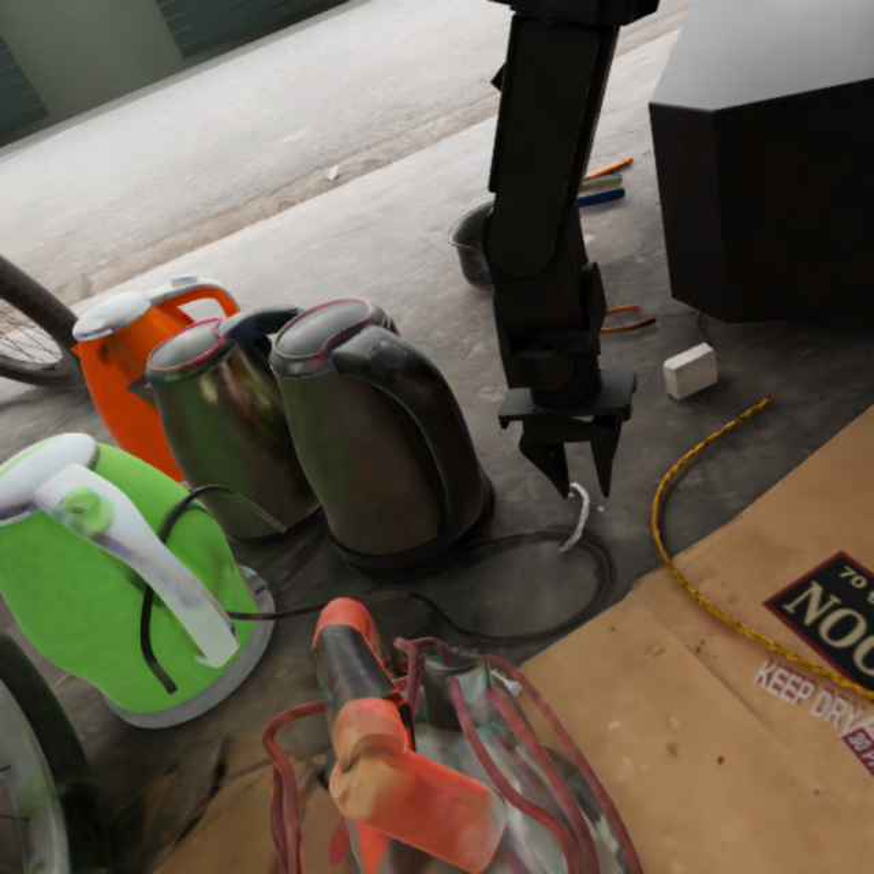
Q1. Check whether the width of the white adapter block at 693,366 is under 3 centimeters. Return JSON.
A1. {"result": false}

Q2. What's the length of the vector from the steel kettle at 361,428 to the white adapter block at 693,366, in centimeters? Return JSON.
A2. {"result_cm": 34.7}

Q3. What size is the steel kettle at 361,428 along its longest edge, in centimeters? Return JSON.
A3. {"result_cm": 23.4}

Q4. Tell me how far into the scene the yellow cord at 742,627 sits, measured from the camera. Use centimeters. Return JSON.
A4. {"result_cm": 47.8}

